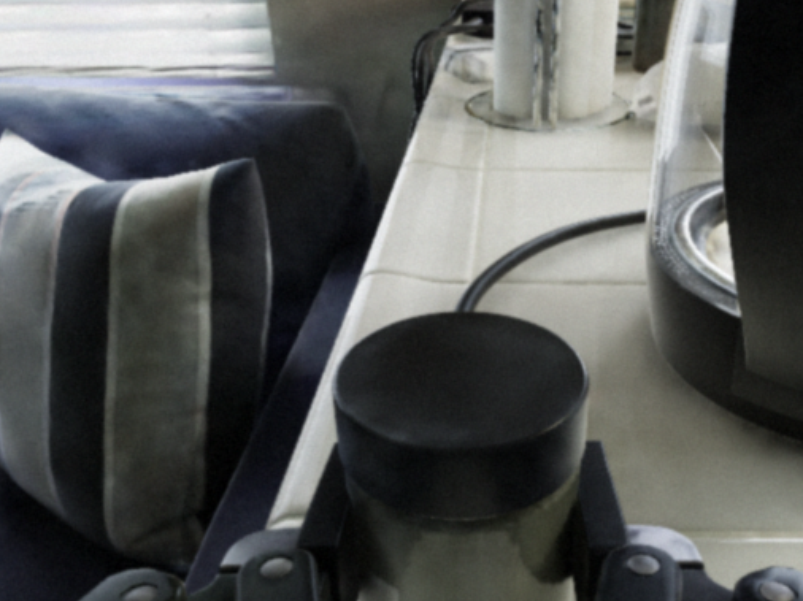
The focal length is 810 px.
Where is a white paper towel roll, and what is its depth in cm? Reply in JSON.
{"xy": [557, 54], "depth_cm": 55.1}
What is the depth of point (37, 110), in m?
1.088
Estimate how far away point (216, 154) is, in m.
1.085
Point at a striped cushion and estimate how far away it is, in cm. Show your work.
Location: (151, 335)
Edge pixels: (84, 535), (128, 180)
Size in pixels = √((128 - 84)² + (535 - 180)²) = 358 px
Physical size ≈ 37.3 cm
Distance from the camera = focal length × physical size / size in pixels = 810 × 37.3 / 358 = 84.4 cm
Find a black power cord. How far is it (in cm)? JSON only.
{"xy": [595, 224], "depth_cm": 40.4}
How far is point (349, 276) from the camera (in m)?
1.091
